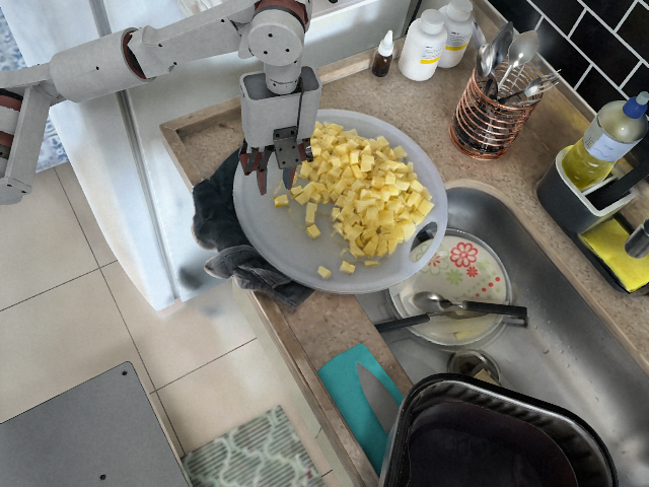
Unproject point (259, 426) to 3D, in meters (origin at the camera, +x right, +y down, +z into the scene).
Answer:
(-0.172, 0.481, 1.514)

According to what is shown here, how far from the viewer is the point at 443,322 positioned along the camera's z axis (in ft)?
3.08

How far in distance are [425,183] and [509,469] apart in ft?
1.41

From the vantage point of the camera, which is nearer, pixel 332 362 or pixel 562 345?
pixel 332 362

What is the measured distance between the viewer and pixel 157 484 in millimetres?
1078

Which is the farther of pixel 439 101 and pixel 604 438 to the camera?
pixel 439 101

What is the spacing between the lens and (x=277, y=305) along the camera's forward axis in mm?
766

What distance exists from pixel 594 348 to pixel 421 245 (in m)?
0.31

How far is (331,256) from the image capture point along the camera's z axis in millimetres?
820

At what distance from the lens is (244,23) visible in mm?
511

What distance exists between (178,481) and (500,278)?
2.292ft

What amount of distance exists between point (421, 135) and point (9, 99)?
607mm

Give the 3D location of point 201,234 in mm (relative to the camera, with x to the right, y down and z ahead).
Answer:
(-175, -12, 819)

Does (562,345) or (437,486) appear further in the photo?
(562,345)

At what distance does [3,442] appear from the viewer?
1.08 meters

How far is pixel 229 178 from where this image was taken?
87.0 cm

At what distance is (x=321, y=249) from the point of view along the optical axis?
2.703ft
